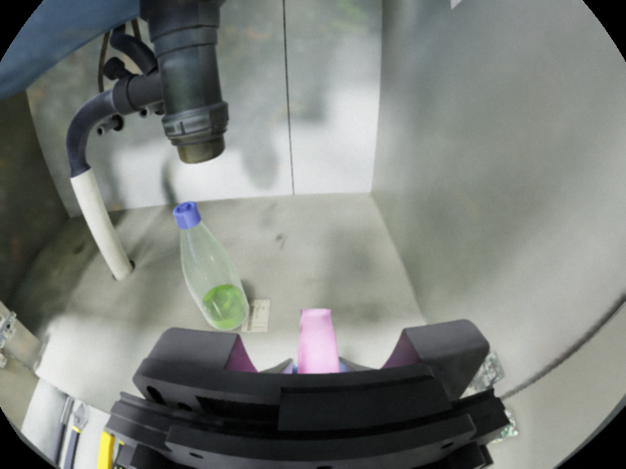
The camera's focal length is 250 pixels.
Prompt: Determine whether the clear bottle at [220, 285] is positioned at a distance of less than 10 centimeters from the camera. Yes or no?
Response: no

Prompt: Determine whether the spot at [296, 114] is positioned at a distance of less than 20 centimeters from the camera. Yes or no?
Response: no

Prompt: Determine whether the spot at [293, 256] is positioned at a distance of less than 20 centimeters from the camera. Yes or no?
Response: no

Prompt: Determine whether the spot at [249, 133] is positioned at a distance of less than 29 centimeters from the camera. Yes or no?
Response: no

Prompt: Determine whether the spot at [521, 219] is positioned at a distance of less than 8.7 centimeters from the camera. Yes or no?
Response: no

Prompt: Determine whether the spot at [502, 362] is positioned at a distance of less than 9 centimeters from the camera. Yes or no?
Response: no

